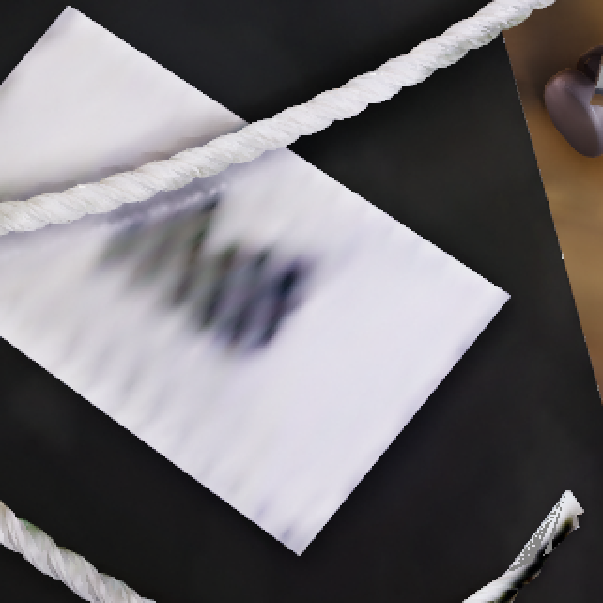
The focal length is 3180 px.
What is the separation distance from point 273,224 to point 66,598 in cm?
14.5

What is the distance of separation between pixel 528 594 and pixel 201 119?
0.645 ft

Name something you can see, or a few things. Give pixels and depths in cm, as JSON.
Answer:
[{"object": "paper card", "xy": [357, 320], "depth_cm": 106.3}, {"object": "white rope", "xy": [506, 12], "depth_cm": 108.5}]

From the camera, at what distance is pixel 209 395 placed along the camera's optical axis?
3.456 ft

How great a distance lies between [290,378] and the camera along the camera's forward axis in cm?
105.6

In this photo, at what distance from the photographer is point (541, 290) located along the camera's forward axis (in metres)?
1.074

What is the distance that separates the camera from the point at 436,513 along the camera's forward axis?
1.049 m

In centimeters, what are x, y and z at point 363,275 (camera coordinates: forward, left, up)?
(106.8, -2.1, 0.9)

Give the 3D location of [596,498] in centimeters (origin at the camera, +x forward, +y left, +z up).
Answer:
(105.3, -9.8, -6.5)

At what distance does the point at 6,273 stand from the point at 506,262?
168mm

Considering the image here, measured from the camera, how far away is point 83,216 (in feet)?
3.520

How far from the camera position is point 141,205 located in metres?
1.074

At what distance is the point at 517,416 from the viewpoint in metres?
1.060

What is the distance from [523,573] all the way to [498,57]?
183 millimetres

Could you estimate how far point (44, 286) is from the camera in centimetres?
106.5
